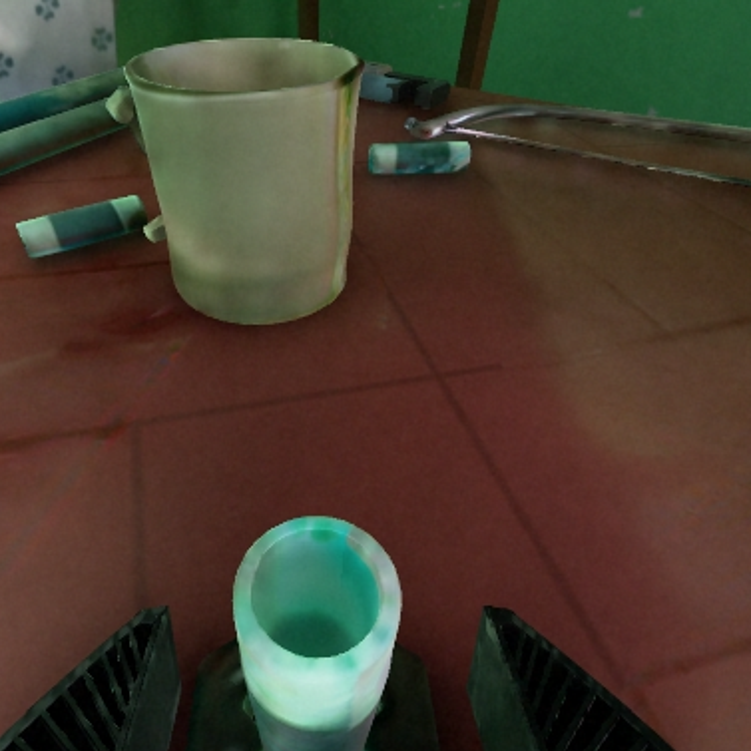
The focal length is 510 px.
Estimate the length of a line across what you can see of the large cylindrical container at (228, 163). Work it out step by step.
Real span ≈ 13.8 cm
Opposite edges: (217, 318), (238, 38)
Apparent span = √((238 − 217)² + (318 − 38)²) = 281 px
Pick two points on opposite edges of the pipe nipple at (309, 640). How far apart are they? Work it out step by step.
Real span ≈ 1.7 cm
Opposite edges: (239, 640), (394, 640)
Apparent span = 394 − 239 = 155 px
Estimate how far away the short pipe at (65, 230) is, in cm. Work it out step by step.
Real span ≈ 6.9 cm
Opposite edges: (22, 241), (145, 210)
Apparent span = √((145 − 22)² + (241 − 210)²) = 127 px
Distance from the camera = focal length × real span / apparent span = 510 × 6.9 / 127 = 27.7 cm
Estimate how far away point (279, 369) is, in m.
0.23
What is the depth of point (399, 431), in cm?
19.9
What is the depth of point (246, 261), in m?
0.23
